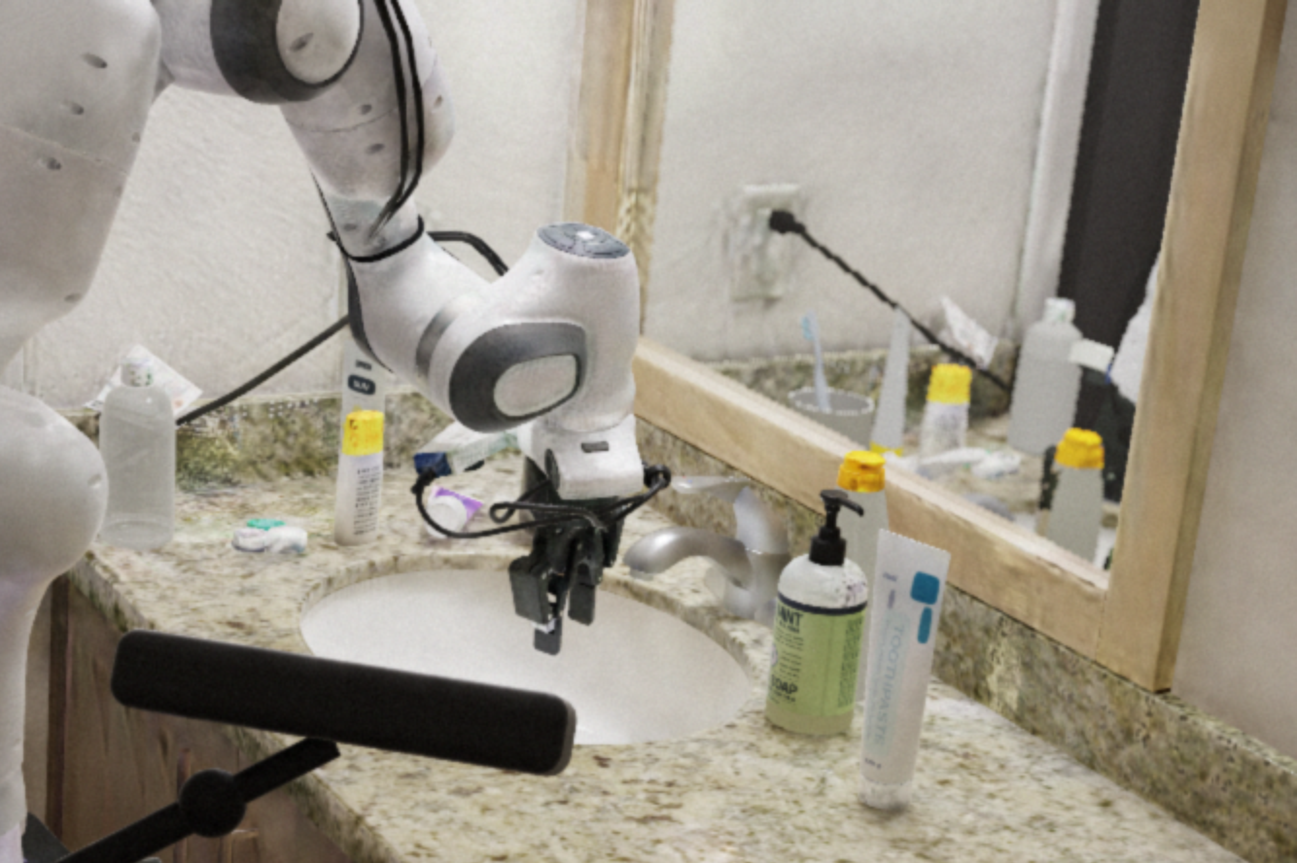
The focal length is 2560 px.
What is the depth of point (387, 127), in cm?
165.2
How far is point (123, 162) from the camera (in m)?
1.49
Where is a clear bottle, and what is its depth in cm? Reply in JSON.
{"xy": [129, 428], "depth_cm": 216.1}
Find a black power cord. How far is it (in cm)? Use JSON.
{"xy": [251, 383], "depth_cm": 228.5}
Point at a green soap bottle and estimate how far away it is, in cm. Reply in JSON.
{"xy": [815, 644], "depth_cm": 189.8}
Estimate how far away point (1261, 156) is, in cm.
171.7
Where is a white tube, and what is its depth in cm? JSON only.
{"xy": [887, 706], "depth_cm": 178.4}
